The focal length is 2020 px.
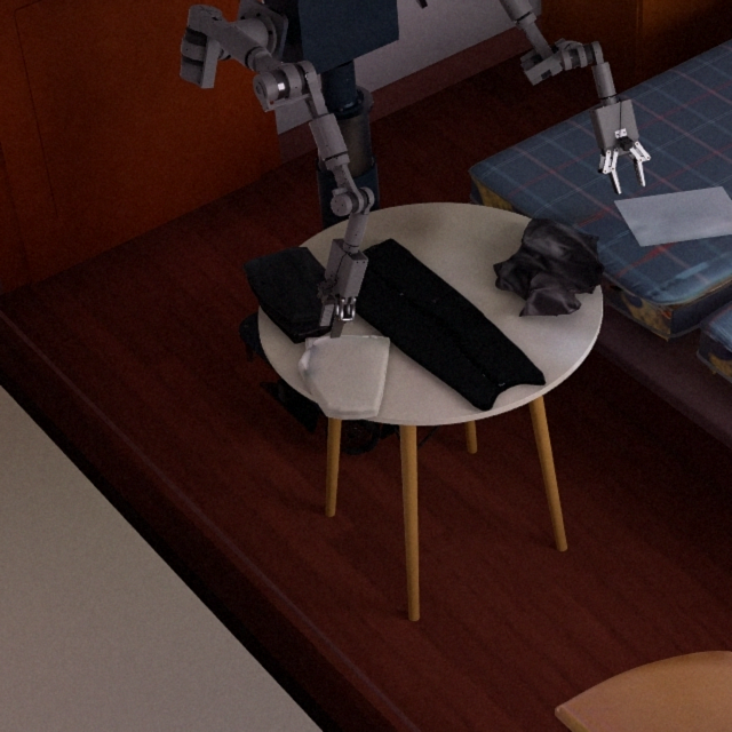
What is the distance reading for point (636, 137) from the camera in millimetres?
4739

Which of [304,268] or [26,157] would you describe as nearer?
[304,268]

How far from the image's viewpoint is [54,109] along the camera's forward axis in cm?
585.1

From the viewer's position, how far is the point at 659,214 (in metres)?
5.267

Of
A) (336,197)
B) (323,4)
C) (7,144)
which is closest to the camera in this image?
(336,197)

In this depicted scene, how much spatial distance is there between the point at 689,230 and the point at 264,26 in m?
1.275

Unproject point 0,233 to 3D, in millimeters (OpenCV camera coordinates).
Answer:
(-1086, -393, 5998)

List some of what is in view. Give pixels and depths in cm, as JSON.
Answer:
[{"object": "grey shirt", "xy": [546, 289], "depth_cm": 470.5}, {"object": "paper sheet", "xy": [660, 225], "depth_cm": 522.9}]

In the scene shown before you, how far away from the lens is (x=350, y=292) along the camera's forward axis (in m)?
4.400

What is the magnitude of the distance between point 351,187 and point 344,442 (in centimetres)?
114.7

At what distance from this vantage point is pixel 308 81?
14.021ft

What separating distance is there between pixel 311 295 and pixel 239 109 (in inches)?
68.97

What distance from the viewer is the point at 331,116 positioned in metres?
4.283

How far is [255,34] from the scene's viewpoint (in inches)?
182.43

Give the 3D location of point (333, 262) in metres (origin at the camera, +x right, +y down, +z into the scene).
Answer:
(-0.071, -0.227, 4.420)

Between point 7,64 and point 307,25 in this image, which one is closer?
point 307,25

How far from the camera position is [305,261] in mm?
4782

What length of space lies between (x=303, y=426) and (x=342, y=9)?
119.4 centimetres
